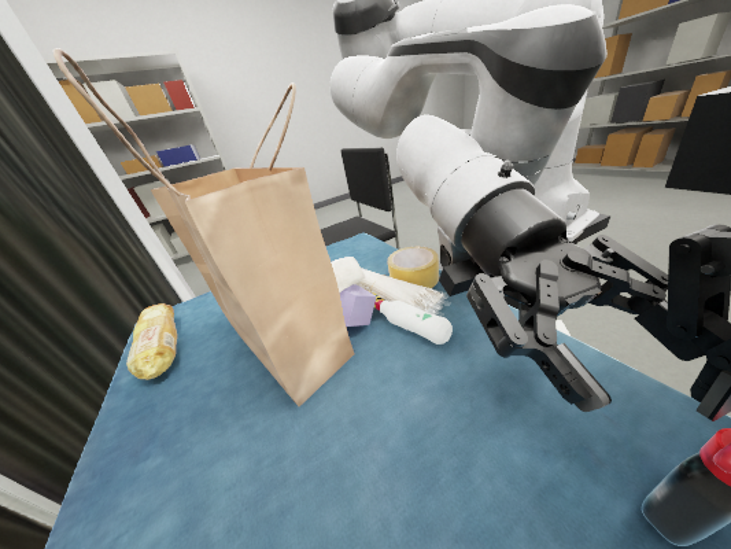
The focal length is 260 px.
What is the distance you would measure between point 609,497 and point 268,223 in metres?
0.37

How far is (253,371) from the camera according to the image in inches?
15.44

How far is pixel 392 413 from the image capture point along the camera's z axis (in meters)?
0.30

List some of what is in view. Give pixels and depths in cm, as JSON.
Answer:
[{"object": "yellow tape roll", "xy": [412, 264], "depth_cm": 54.8}, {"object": "paper bag", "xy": [244, 258], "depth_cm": 23.4}, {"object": "yellow snack packet", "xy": [155, 347], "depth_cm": 41.1}, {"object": "white bottle", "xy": [424, 327], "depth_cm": 36.2}, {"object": "black bottle", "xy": [691, 492], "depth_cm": 15.4}]

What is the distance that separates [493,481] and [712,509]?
129 millimetres

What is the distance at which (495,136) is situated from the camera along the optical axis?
10.84 inches

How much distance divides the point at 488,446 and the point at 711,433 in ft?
0.63

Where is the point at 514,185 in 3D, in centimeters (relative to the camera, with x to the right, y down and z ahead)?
(13.3, -7.8, 22.6)

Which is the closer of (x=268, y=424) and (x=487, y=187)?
(x=487, y=187)

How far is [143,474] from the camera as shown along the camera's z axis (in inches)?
11.52

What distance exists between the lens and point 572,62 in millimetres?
211

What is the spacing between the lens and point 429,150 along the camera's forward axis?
27.8 cm

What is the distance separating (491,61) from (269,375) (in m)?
0.46

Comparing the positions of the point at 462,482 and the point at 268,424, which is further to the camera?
the point at 268,424

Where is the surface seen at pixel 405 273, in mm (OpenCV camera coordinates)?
(73, -2, 466)

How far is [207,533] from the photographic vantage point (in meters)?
0.24

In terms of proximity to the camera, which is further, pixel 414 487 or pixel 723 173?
pixel 414 487

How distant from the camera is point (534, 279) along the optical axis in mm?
198
